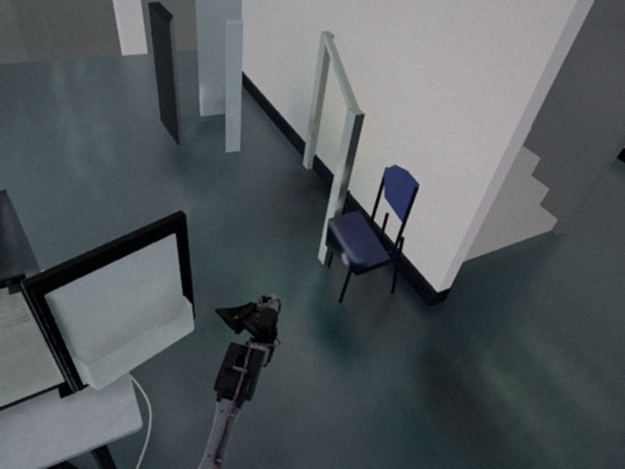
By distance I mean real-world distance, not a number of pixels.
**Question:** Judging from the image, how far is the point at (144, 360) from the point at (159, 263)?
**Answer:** 0.33 m

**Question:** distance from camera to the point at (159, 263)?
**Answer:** 1.23 m

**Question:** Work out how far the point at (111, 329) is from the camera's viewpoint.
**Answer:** 1.23 m

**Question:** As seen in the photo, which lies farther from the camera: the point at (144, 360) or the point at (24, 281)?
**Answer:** the point at (144, 360)

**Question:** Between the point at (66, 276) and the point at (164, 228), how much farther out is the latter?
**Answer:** 0.15 m

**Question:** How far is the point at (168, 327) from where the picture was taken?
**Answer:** 1.34 m

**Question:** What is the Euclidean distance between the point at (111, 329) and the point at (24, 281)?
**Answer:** 0.31 m

